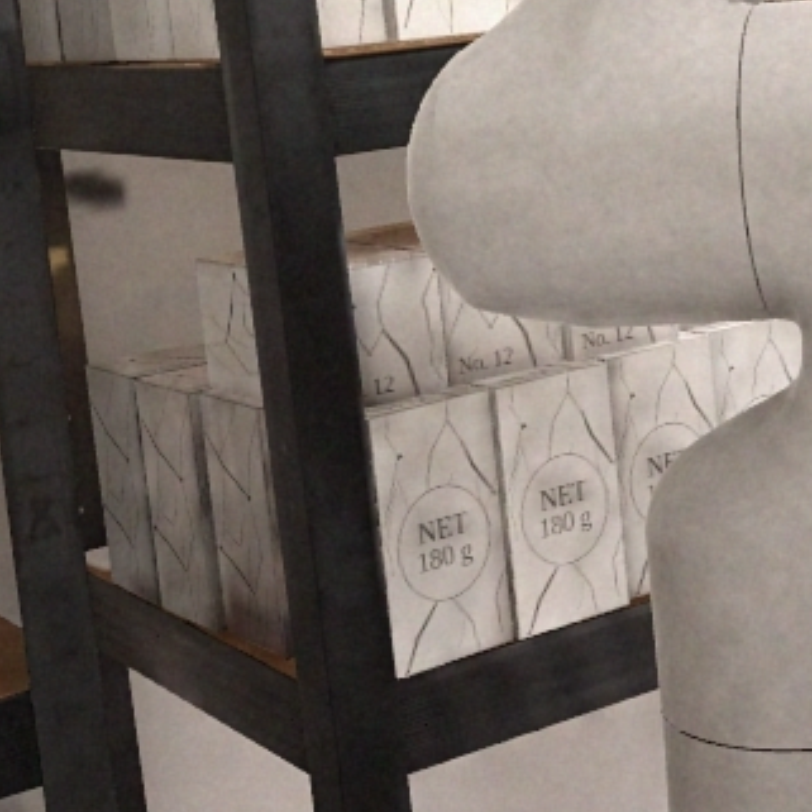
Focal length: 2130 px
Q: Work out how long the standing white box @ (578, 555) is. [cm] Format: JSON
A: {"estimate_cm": 15}
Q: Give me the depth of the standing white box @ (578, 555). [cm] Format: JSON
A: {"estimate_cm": 120}
